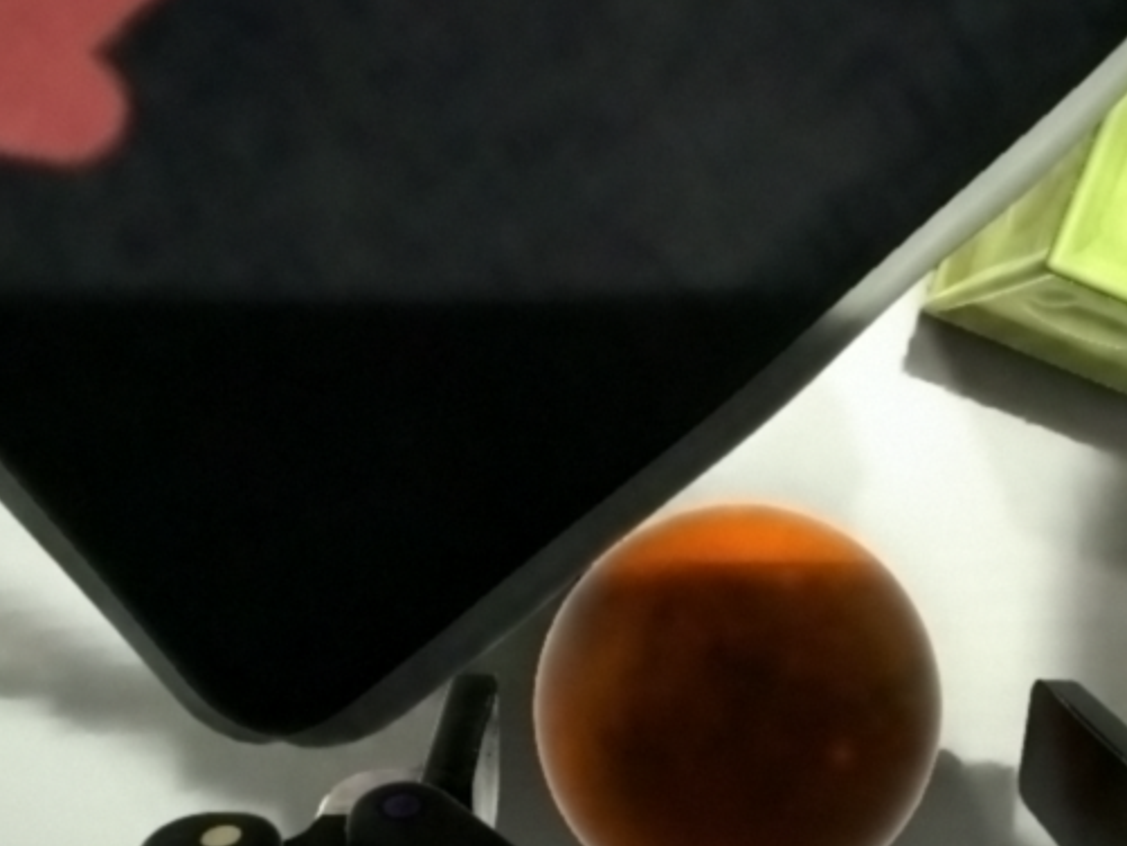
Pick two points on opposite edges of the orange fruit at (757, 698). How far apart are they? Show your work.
Actual size ≈ 6.7 cm
Edges: (555, 800), (922, 617)
Size in the image = sqrt((922 - 555)^2 + (800 - 617)^2) = 410 px
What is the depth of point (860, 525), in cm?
21.1
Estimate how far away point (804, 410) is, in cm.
20.9
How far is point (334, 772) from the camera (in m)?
0.212
